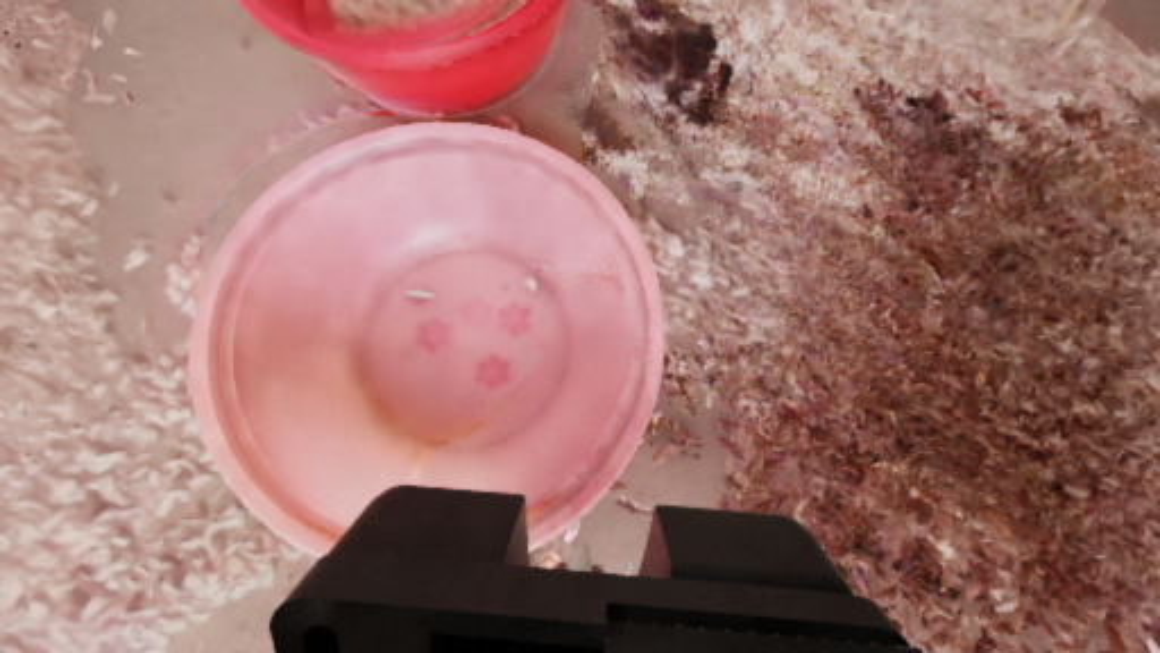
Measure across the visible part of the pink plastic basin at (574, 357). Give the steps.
Real size ≈ 36.6 cm
Opposite edges: (190, 343), (665, 333)
Size in the image = √((665 - 190)² + (343 - 333)²) = 475 px
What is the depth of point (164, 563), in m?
0.368
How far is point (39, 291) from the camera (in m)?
0.412
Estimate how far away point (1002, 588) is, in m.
0.339
